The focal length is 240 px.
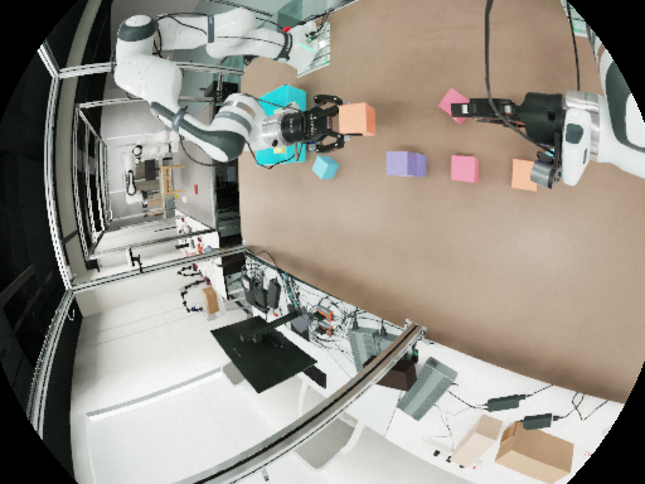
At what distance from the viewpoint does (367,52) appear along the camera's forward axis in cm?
60.4

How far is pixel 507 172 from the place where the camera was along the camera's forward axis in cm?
42.8

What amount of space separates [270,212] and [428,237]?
817 millimetres

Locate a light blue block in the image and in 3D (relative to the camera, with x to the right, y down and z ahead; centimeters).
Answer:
(326, 165), at (1.5, -25.7, 76.9)

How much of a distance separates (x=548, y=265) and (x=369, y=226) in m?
0.557

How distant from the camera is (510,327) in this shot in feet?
1.541

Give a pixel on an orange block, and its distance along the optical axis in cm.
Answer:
(364, 124), 41.2 cm

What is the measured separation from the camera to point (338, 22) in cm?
63.5

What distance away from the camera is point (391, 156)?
0.532 meters

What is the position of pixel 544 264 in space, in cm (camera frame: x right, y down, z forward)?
(53.6, 5.3, 39.0)

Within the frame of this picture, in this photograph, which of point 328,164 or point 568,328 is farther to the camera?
point 328,164

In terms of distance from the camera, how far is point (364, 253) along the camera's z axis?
0.805 meters

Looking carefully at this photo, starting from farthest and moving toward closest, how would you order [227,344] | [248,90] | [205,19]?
[248,90] > [227,344] > [205,19]

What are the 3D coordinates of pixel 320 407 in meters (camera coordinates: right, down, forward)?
(-0.004, 0.347, 0.413)

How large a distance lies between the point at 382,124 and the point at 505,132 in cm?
36.6

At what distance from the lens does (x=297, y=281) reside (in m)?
1.146

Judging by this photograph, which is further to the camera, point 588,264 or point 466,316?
point 466,316

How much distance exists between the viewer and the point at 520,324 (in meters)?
0.447

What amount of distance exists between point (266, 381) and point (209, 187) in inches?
65.20
